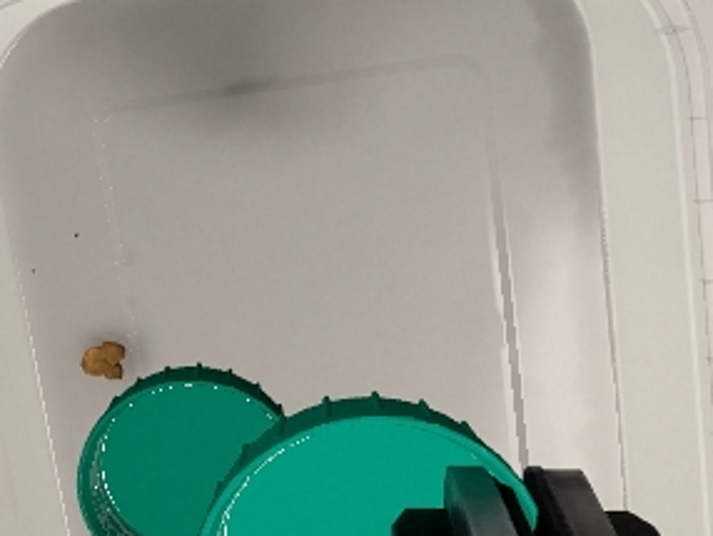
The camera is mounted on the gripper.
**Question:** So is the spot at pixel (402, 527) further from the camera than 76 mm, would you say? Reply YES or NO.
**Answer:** YES

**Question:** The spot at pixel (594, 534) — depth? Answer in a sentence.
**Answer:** Seen from the camera, the spot at pixel (594, 534) lies at a depth of 147 mm.

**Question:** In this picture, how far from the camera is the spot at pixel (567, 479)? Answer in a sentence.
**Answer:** The photo places the spot at pixel (567, 479) at a depth of 161 mm.

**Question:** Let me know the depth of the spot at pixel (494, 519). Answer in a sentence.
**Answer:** The distance from the camera to the spot at pixel (494, 519) is 150 mm.

